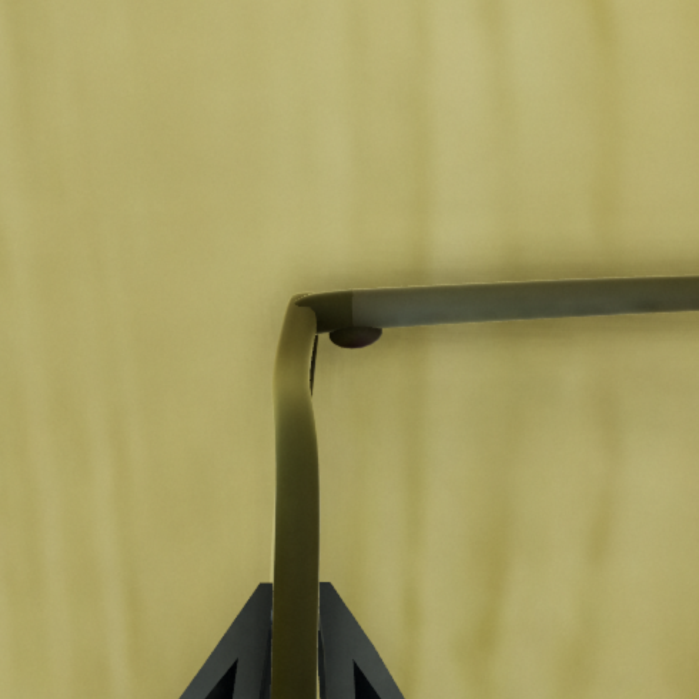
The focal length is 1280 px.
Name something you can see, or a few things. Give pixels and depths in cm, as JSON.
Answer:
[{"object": "olive brown sunglasses", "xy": [300, 494], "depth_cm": 10.1}]

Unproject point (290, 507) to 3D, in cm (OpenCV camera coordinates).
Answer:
(-0.5, 1.2, 10.1)

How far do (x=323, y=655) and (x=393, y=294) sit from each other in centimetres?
4.4

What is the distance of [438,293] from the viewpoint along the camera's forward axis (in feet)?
0.45

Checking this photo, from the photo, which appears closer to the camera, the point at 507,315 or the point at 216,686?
the point at 216,686

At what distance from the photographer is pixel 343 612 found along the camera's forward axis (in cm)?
11.1

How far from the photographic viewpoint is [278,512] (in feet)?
0.33

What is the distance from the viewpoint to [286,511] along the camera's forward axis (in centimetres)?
10.1

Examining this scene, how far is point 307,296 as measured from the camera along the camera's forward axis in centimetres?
14.0

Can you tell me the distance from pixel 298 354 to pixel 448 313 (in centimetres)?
2.0

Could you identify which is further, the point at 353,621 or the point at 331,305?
the point at 331,305

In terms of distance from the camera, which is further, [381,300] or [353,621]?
[381,300]

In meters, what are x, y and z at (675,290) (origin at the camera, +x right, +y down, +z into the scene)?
(0.034, -0.006, 0.135)

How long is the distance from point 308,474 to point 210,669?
0.02 meters

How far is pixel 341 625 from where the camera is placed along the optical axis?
110mm

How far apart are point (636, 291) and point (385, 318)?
0.03 metres

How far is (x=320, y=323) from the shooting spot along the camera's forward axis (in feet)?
0.45

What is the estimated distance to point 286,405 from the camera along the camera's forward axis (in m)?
0.11
